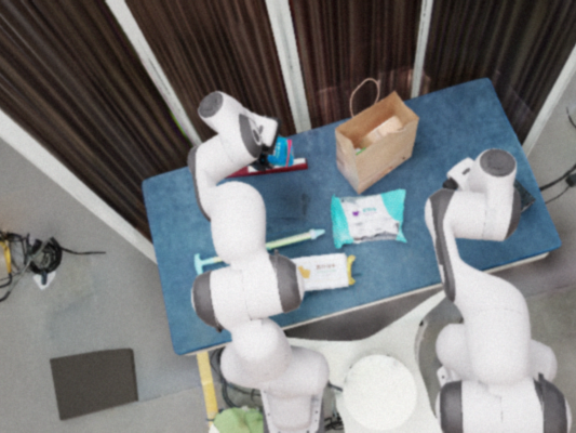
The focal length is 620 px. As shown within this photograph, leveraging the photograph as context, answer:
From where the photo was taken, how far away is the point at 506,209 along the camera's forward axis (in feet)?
4.035

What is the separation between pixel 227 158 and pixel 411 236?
72.0 centimetres

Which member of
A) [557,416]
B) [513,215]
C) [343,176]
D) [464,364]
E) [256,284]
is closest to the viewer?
[557,416]

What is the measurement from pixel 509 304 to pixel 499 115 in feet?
3.472

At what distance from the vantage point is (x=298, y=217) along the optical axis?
194.4cm

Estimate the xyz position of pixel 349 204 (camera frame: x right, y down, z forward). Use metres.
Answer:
(0.190, -0.038, 1.911)

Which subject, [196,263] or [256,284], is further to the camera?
[196,263]

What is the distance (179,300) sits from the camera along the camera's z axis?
1.898 m

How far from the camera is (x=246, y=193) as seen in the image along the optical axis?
1.224 m

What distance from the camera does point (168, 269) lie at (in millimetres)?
1939

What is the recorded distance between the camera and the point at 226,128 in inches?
55.00

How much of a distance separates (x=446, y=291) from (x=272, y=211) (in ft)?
2.895

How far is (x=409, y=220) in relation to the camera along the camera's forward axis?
6.217 feet

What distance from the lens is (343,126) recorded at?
1752 millimetres

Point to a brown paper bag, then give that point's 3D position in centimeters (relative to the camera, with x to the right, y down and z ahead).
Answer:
(370, 159), at (23.8, -16.4, 179.6)

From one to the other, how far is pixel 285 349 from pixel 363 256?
2.261ft

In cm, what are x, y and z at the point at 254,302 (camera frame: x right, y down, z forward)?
(-6.2, 16.0, 114.9)

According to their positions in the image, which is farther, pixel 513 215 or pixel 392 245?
pixel 392 245
